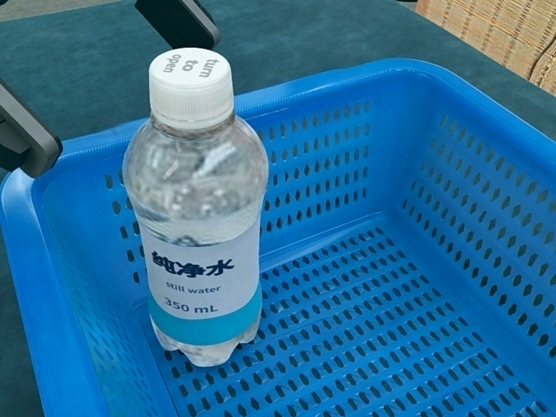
Operator: How far does the camera sit from the clear water bottle at (222, 188)?
A: 20.0cm
B: 10.8cm
C: 5.8cm
Robot: A: 20.0cm
Operator: From the camera, how far is the blue basket at (58, 300)?
A: 19.6cm
B: 42.4cm
Robot: A: 19.6cm
Operator: What's the distance from my viewpoint to pixel (398, 19)?
A: 33.0cm
B: 62.7cm
Robot: B: 62.7cm
